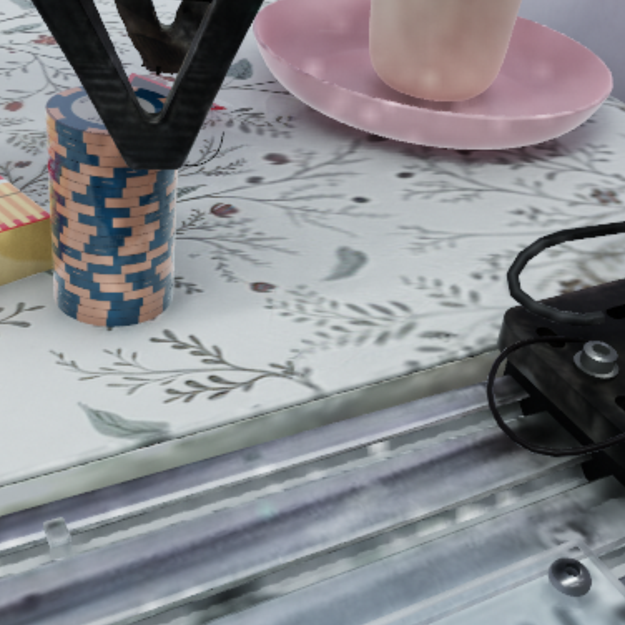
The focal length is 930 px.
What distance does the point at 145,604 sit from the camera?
0.221m

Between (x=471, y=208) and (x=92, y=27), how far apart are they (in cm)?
22.7

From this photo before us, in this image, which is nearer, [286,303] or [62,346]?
[62,346]

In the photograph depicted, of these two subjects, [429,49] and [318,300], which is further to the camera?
[429,49]

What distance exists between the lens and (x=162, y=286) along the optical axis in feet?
1.018

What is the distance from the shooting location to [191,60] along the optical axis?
227 millimetres

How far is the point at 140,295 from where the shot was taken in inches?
11.97

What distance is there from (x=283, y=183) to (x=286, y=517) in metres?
0.195

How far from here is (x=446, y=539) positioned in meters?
0.245

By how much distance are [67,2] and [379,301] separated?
0.539 feet

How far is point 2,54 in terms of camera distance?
492 mm

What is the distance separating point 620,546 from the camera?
0.251m

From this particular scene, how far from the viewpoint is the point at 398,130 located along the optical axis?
16.97 inches

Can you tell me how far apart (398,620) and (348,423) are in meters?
0.069

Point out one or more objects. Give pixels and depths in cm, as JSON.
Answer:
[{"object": "cream cup", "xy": [446, 29], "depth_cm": 46.3}, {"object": "pink plate", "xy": [295, 42], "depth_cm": 53.2}]

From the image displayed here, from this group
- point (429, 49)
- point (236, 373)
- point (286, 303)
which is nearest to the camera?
point (236, 373)

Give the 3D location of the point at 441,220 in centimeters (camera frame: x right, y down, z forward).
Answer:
(5.6, -4.0, 39.5)

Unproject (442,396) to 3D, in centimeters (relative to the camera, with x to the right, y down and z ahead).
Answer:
(4.2, 2.6, 29.3)
